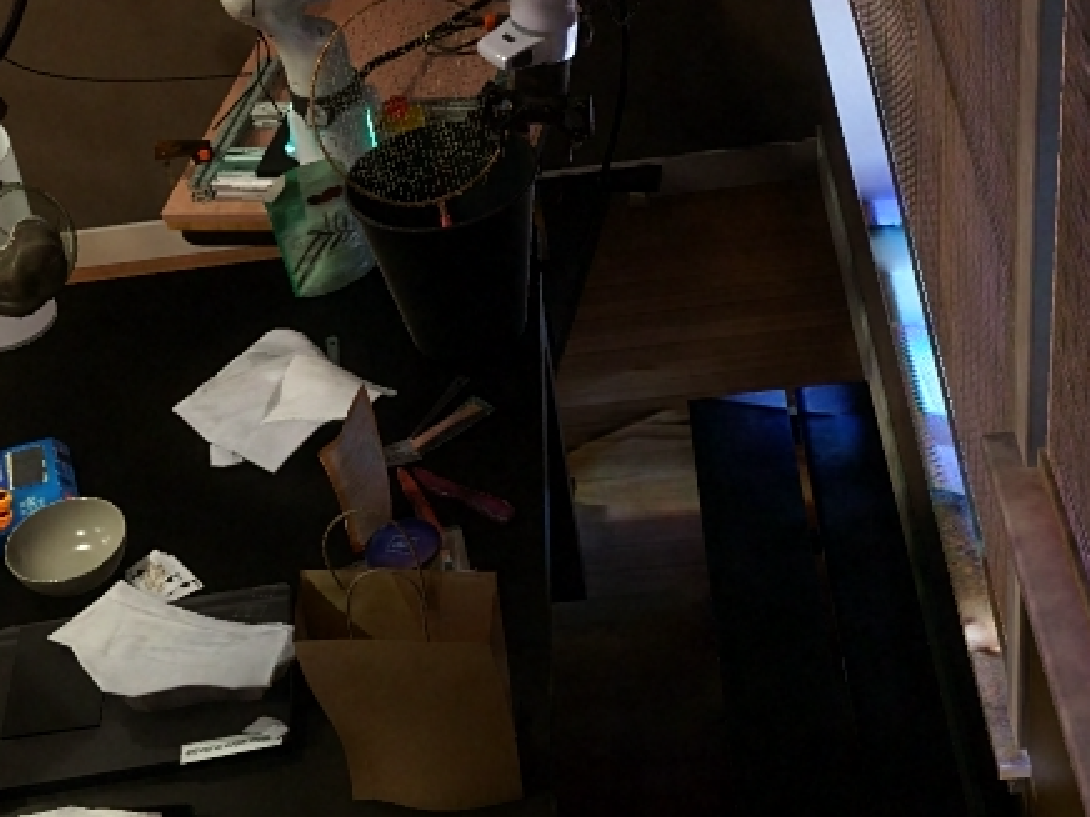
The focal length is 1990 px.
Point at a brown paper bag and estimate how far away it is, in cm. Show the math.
Pixel: (441, 655)
Opposite edges: (302, 672), (504, 648)
Size in pixels = √((504 − 302)² + (672 − 648)²) = 203 px
Real size ≈ 21.9 cm
Distance from the camera = focal length × real size / size in pixels = 1990 × 21.9 / 203 = 214.7 cm
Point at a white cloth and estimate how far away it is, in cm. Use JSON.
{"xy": [126, 643], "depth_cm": 245.0}
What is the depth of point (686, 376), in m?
3.989
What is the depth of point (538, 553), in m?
2.562
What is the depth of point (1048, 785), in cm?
233.2
